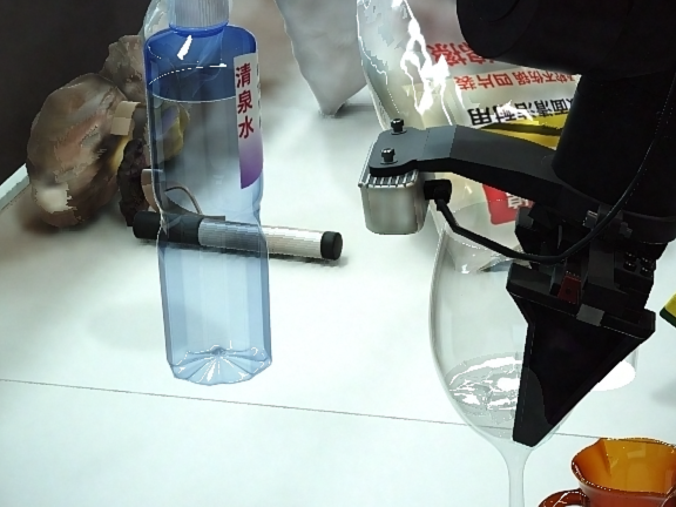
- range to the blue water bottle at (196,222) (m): 1.65
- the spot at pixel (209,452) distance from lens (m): 1.62
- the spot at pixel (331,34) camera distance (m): 2.07
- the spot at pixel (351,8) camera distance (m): 2.06
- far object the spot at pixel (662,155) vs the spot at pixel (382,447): spot at pixel (382,447)
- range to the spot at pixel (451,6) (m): 1.89
